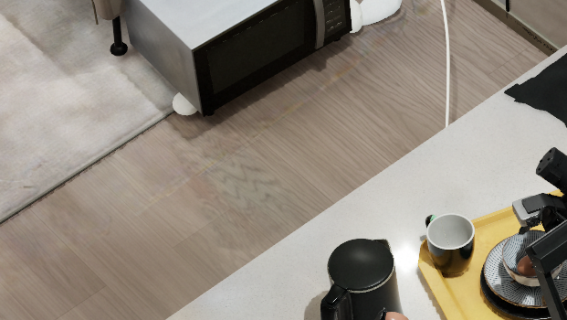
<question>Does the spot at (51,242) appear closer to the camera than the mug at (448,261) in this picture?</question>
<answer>No</answer>
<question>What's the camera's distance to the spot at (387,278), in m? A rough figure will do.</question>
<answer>Roughly 4.0 m</answer>
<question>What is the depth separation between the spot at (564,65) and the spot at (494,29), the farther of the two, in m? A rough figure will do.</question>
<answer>Roughly 1.3 m</answer>
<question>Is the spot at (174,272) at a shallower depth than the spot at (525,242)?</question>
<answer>No</answer>
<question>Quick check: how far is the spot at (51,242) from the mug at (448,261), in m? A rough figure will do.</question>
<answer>Roughly 1.6 m</answer>
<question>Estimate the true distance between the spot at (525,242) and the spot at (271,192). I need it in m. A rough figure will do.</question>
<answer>Roughly 1.4 m</answer>
